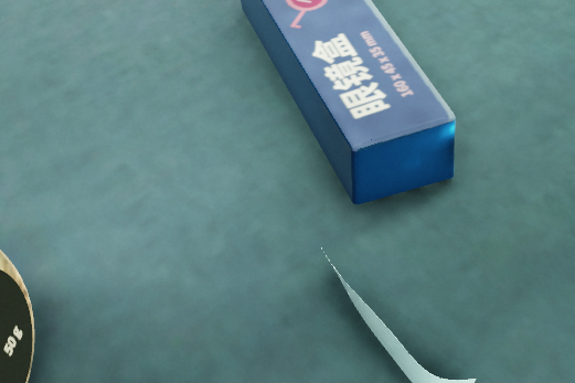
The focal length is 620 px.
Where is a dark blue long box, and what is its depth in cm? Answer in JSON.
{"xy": [393, 131], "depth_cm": 23.5}
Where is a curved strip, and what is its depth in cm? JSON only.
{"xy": [421, 375], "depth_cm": 20.6}
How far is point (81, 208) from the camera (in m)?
0.279
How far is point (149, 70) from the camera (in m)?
0.328
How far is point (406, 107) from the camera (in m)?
0.242
